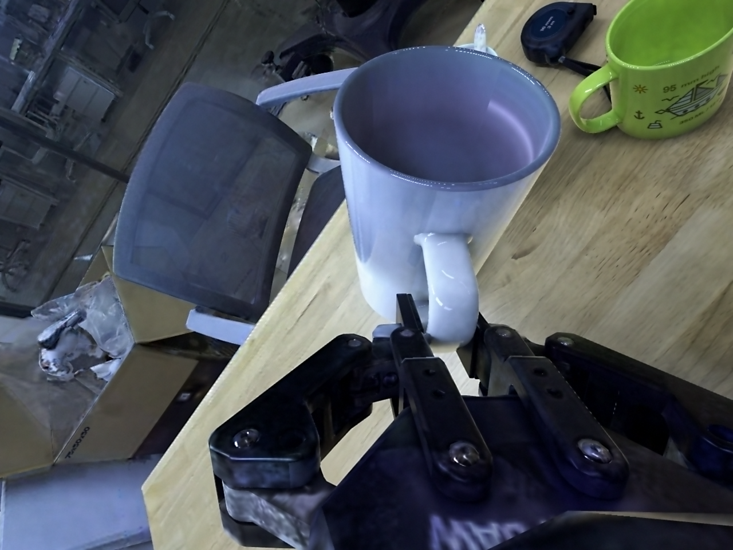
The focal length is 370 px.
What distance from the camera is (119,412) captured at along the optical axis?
1302 mm

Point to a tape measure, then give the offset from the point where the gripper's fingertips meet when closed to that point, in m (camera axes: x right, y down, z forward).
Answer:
(550, 45), offset (0.173, -0.271, 0.231)

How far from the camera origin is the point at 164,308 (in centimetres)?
138.4

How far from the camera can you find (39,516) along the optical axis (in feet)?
4.180

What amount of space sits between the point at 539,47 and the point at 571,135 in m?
0.110

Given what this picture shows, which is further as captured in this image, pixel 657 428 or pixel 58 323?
pixel 58 323

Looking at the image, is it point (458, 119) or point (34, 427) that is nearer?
point (458, 119)

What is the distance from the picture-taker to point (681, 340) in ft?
0.962

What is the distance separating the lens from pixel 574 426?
7.7 centimetres

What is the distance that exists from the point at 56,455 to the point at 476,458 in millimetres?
1803

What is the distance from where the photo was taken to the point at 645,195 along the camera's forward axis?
1.106 ft

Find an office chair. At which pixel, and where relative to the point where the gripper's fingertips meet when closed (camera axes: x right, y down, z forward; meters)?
(212, 226), offset (-0.367, -0.125, 0.627)

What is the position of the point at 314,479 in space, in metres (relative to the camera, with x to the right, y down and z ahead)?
(-0.011, 0.045, 0.080)

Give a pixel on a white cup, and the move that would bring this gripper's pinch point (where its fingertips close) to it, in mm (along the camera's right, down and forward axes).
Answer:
(489, 127), offset (28, -88, 0)

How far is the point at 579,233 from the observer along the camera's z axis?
1.182ft

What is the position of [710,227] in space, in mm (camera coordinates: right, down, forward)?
(286, -39, 303)

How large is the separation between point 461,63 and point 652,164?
290mm

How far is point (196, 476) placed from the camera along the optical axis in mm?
582

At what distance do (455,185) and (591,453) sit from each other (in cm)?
7.8

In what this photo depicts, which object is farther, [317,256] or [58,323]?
[58,323]
